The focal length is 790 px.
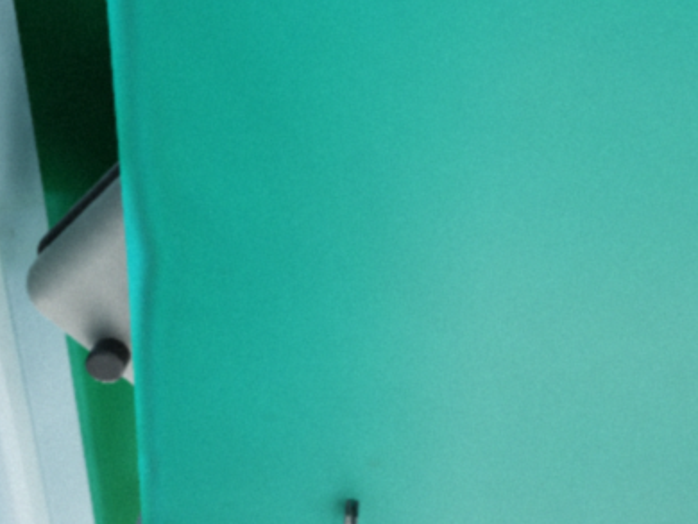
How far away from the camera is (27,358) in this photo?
37.57 inches

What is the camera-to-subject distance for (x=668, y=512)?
185mm

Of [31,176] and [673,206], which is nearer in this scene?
[673,206]

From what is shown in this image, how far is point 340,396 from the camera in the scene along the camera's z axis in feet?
0.565

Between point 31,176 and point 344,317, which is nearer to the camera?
point 344,317

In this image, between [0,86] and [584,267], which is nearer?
[584,267]

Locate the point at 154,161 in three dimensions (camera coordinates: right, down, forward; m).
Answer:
(-0.036, -0.018, 0.149)

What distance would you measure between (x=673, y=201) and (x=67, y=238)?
29.10 inches

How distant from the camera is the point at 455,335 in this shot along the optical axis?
0.537ft

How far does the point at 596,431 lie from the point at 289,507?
0.246 ft

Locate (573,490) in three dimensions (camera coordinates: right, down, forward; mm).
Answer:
(53, 54, 183)

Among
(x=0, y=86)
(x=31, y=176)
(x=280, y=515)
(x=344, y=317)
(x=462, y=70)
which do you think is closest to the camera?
(x=462, y=70)

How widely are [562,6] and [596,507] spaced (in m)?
0.117

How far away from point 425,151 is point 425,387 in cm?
5.4

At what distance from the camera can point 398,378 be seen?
0.169 meters

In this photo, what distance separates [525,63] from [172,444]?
0.113 meters

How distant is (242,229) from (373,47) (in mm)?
43

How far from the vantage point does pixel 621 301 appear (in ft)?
0.519

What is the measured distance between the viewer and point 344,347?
0.166m

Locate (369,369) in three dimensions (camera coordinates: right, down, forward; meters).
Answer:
(0.004, 0.023, 0.169)

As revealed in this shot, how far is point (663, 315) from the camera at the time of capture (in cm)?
15.9

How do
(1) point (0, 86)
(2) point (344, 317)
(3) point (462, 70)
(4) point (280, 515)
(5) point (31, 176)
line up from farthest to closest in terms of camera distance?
(5) point (31, 176), (1) point (0, 86), (4) point (280, 515), (2) point (344, 317), (3) point (462, 70)

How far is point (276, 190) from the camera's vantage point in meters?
0.150
